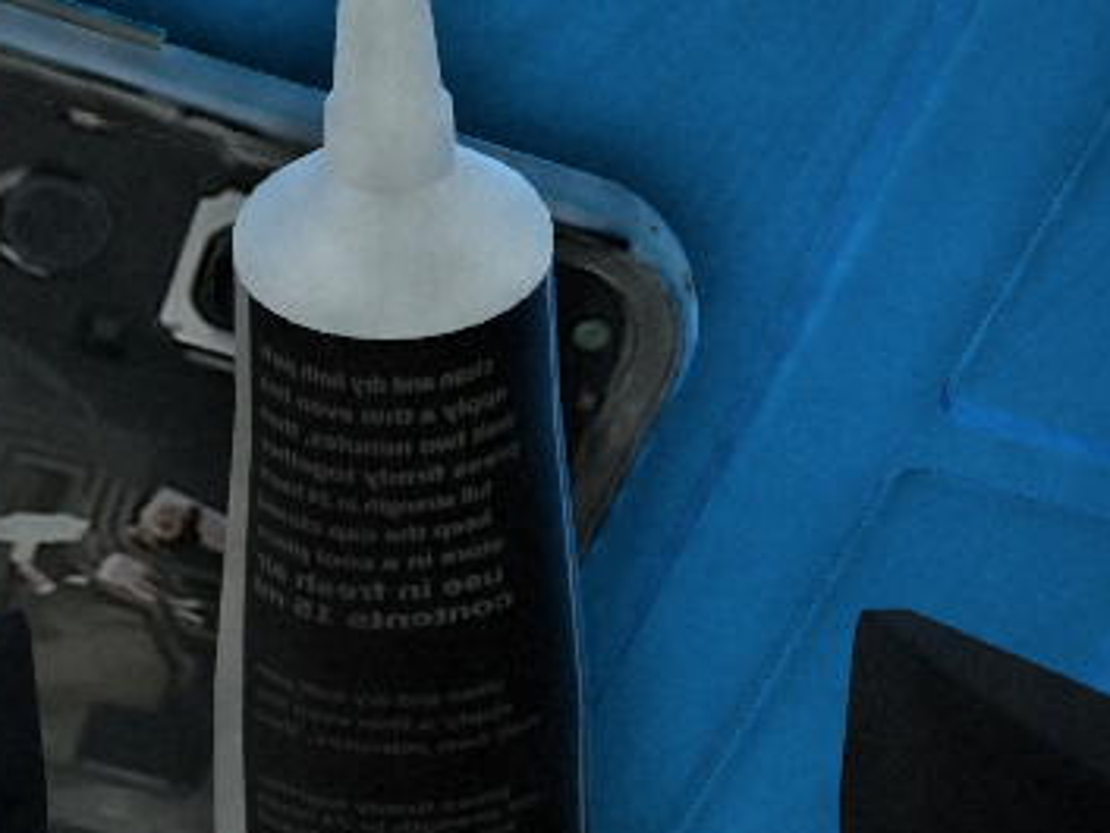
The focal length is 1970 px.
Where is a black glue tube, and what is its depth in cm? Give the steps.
Pixel: (451, 774)
Endpoints: (230, 484), (568, 472)
Size in pixels = sqrt((568 - 230)^2 + (484 - 472)^2) = 338 px
Actual size ≈ 2.1 cm
Distance from the camera = focal length * actual size / size in pixels = 1970 * 2.1 / 338 = 12.2 cm
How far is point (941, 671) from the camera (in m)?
0.08
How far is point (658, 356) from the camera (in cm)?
13.3
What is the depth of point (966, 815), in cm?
8.0
